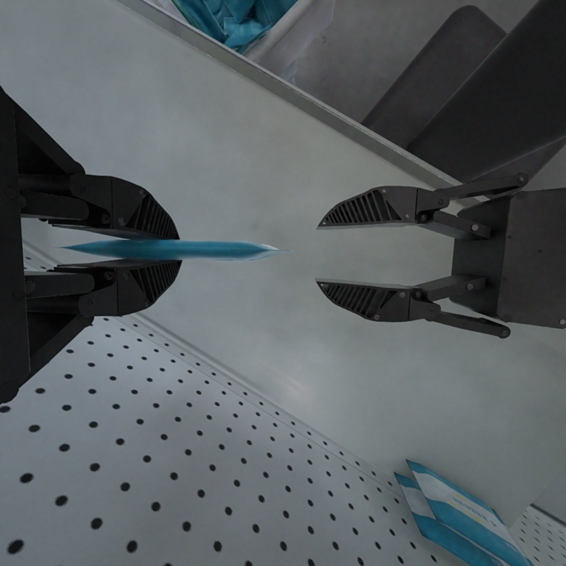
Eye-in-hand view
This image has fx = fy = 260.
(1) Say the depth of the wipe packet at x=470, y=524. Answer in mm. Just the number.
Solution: 276
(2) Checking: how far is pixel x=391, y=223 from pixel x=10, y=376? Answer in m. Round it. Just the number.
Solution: 0.19
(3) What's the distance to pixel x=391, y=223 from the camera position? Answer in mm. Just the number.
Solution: 173
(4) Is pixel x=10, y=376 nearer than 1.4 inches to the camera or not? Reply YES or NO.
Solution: NO.
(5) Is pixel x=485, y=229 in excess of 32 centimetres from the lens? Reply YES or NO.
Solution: NO.
